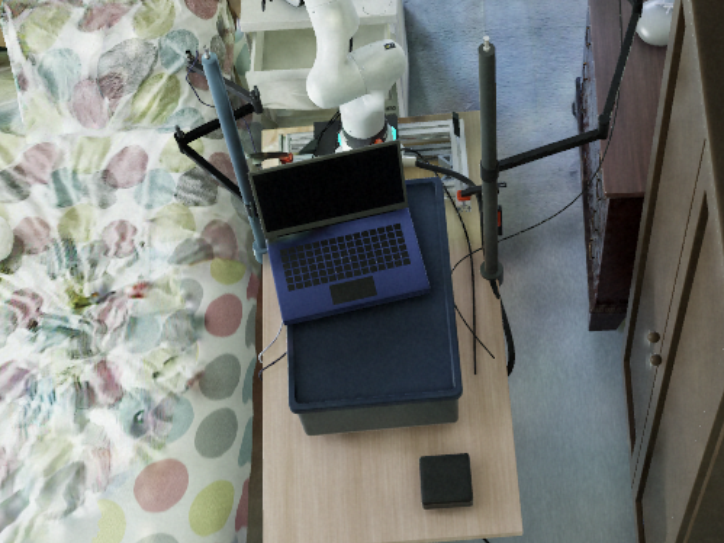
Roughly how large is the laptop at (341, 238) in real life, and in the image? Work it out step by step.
True size ~ 36.8 cm
Edges: (323, 155), (357, 309)
Size in pixels = sqrt((357 - 323)**2 + (309 - 155)**2) = 158 px
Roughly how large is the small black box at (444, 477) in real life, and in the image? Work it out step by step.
True size ~ 12.5 cm
Edges: (443, 454), (447, 507)
Size in pixels = sqrt((447 - 443)**2 + (507 - 454)**2) = 53 px
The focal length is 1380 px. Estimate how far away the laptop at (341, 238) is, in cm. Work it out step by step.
Depth = focal length * true size / size in pixels = 1380 * 36.8 / 158 = 321.4 cm
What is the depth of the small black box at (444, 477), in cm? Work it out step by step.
Depth = focal length * true size / size in pixels = 1380 * 12.5 / 53 = 325.5 cm
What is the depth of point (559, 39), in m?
4.74
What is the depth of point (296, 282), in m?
3.27
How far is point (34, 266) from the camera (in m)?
4.00
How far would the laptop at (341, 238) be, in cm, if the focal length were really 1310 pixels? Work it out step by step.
Depth = focal length * true size / size in pixels = 1310 * 36.8 / 158 = 305.1 cm
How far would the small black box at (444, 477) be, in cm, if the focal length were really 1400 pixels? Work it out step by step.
Depth = focal length * true size / size in pixels = 1400 * 12.5 / 53 = 330.2 cm
